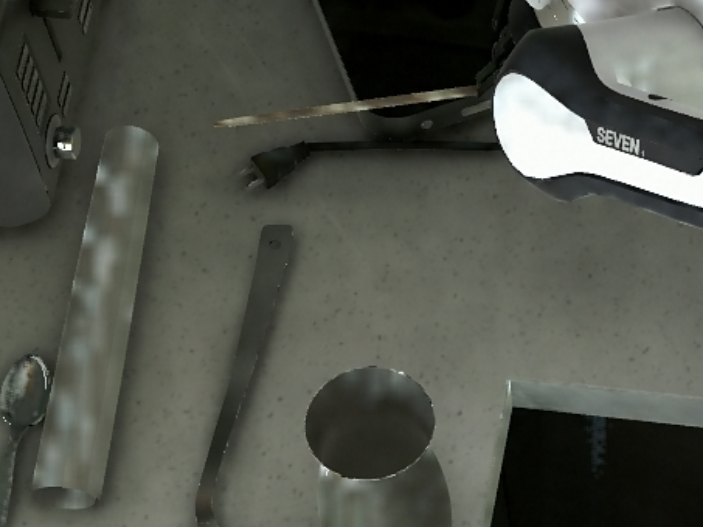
Operator: depth from camera for the metal pitcher at pixel 371,430
Robot: 2.33 m
Operator: Work out how far the metal kitchen utensil at pixel 269,284 is from the wooden skewer at pixel 359,104.
Robot: 0.15 m
Operator: Where along the depth axis is the wooden skewer at pixel 359,104, counting from the camera?
Robot: 2.42 m
Operator: Judging from the image, how far is the spot at pixel 682,312 from the metal pitcher at pixel 371,430?
Robot: 0.25 m
